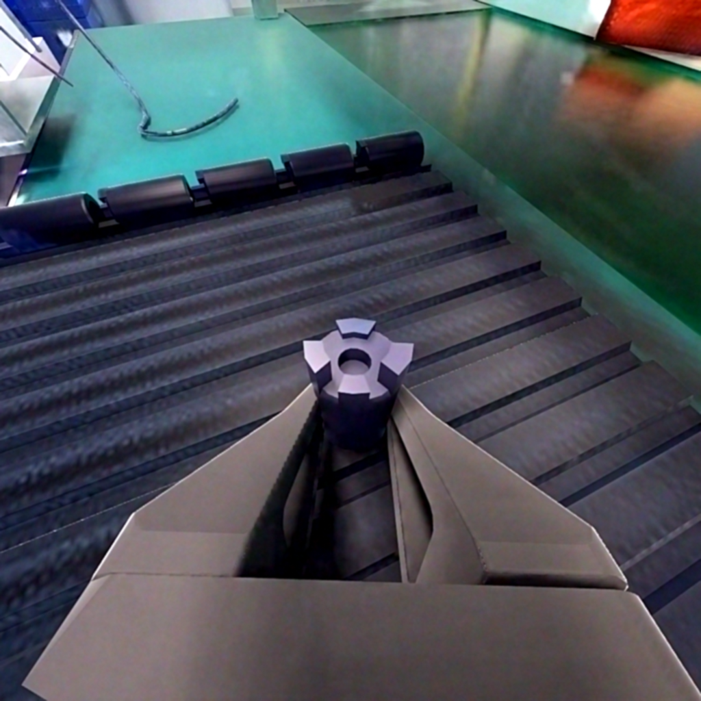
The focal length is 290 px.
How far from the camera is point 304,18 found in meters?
0.601

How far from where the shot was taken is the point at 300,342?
0.156 meters

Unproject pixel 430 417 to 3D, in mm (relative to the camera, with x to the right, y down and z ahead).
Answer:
(21, 18, 78)

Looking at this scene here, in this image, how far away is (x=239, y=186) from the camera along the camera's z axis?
0.696 ft

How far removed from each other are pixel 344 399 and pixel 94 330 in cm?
16.2

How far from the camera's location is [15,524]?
0.114m

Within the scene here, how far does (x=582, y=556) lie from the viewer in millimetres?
38

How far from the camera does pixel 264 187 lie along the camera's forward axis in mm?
218

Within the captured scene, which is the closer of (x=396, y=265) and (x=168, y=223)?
(x=396, y=265)

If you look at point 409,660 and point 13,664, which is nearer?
point 409,660

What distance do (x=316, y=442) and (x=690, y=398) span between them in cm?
17.8

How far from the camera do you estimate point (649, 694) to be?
0.094ft

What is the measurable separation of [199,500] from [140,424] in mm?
111

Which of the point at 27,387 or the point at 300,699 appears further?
the point at 27,387

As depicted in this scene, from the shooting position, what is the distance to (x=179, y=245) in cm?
19.7

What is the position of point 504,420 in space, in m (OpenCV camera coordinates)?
(0.072, 0.033, 0.137)

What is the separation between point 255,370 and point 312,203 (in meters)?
0.144
